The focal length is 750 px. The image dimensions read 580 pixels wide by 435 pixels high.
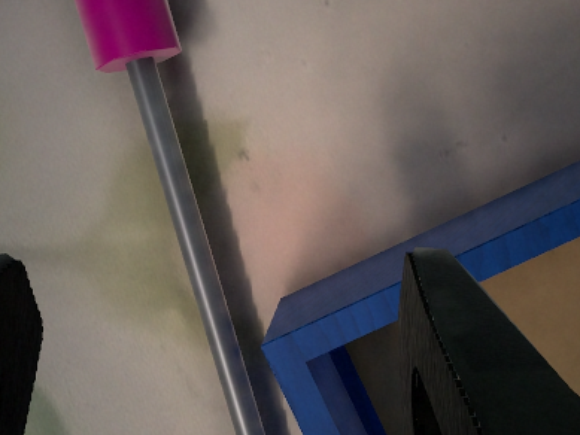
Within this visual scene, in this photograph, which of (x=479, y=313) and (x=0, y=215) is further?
(x=0, y=215)

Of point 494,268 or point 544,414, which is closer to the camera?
point 544,414

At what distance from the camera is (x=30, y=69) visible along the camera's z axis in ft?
0.58

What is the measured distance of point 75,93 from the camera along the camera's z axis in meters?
0.18

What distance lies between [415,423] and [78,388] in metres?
0.12

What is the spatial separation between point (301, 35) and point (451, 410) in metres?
0.13

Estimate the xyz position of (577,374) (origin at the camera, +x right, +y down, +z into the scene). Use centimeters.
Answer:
(6.5, 3.6, 16.7)

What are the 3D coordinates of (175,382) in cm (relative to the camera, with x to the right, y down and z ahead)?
(-2.7, 4.0, 18.2)

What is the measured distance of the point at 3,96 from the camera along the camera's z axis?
17.9 cm

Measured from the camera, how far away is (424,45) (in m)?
0.17

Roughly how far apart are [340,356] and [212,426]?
1.48 inches

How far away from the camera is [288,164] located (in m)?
0.18

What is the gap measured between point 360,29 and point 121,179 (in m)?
0.07

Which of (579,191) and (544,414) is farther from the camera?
(579,191)

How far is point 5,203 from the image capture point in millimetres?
181

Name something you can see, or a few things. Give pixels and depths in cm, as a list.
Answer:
- rod (112, 3): 15.7 cm

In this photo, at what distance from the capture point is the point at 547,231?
0.420ft

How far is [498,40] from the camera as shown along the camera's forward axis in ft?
0.56
